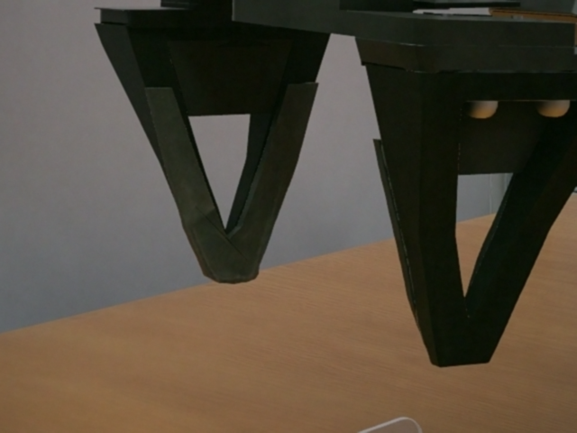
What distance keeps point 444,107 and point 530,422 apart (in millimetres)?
227

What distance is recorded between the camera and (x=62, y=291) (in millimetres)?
799

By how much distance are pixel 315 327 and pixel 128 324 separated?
2.93 inches

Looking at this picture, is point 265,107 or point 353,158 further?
point 353,158

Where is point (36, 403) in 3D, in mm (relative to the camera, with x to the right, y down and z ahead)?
(-85, 63, 578)

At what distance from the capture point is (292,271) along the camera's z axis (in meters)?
0.767

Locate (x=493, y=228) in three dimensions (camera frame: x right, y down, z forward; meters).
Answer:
(0.047, 0.003, 0.392)

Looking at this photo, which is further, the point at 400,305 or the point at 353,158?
the point at 353,158

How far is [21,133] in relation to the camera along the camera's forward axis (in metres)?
0.770

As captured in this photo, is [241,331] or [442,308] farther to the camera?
[241,331]

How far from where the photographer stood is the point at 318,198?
91.6cm

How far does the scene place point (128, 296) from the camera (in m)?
0.829

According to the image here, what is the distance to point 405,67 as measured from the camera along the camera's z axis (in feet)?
1.136

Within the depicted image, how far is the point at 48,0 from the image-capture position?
771 mm

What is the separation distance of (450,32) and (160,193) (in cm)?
49.9

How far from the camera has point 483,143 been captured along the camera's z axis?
37.6 centimetres

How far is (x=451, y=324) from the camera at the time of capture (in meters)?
0.383

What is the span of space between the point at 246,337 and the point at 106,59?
0.198m

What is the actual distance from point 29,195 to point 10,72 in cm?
5.7

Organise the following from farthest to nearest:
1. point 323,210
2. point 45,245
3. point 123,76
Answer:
point 323,210, point 45,245, point 123,76

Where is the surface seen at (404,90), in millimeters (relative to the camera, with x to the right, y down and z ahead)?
(24, -26, 350)

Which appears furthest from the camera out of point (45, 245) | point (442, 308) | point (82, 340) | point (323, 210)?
point (323, 210)

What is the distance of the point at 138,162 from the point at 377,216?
0.590 feet
